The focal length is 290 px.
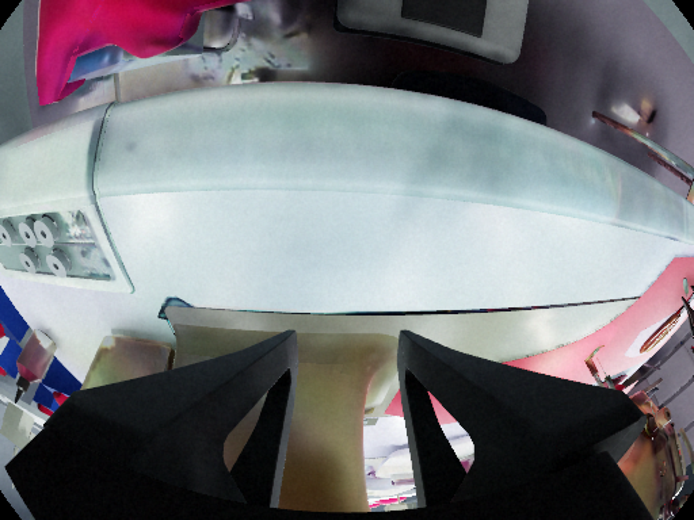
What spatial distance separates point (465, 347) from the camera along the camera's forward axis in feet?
0.69

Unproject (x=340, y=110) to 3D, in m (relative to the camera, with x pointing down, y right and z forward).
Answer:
(-0.066, -0.003, 0.115)

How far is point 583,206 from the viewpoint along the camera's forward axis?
133 mm

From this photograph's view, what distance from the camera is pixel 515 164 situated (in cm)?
12.5

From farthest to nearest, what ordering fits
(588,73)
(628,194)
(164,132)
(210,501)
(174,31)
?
(588,73) → (174,31) → (628,194) → (164,132) → (210,501)

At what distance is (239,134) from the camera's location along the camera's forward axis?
0.11 metres

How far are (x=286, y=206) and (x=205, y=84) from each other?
84.8 centimetres

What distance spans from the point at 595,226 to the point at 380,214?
6.00 inches

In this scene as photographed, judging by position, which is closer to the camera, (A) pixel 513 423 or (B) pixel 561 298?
(A) pixel 513 423

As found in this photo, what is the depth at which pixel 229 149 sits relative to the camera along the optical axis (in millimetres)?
111

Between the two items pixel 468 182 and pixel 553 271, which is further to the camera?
pixel 553 271

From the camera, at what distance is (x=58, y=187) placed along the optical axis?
100 millimetres

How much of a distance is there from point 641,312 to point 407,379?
39.5 cm

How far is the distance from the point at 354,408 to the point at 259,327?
83 mm

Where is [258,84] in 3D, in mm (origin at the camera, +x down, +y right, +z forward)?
(-82, -42, 113)

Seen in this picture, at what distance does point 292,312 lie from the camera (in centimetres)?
17.1

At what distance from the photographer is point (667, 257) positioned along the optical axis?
0.17 meters
